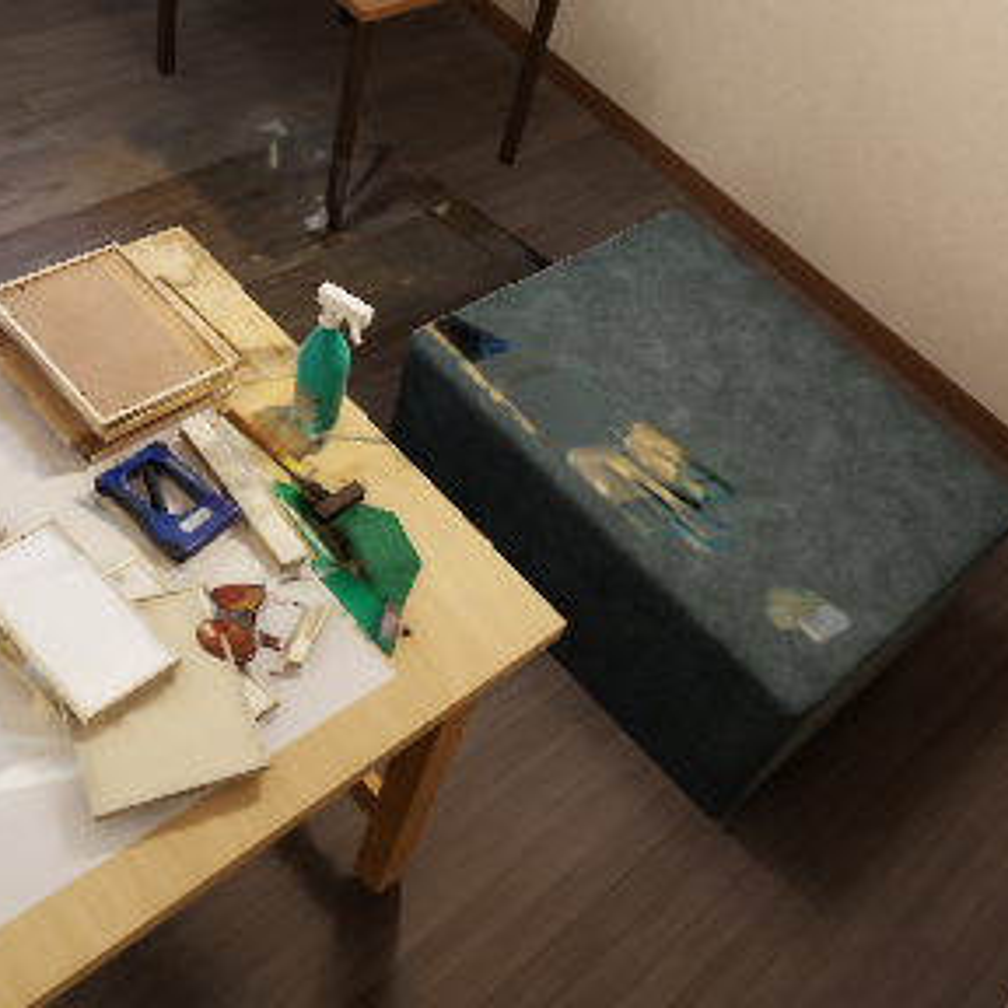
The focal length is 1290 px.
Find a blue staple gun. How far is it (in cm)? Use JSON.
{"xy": [159, 530], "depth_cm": 181.3}
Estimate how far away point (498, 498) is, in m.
2.888
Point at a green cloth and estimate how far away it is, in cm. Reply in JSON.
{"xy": [372, 540], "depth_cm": 192.3}
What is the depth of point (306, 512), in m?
1.924
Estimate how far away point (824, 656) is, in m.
2.591
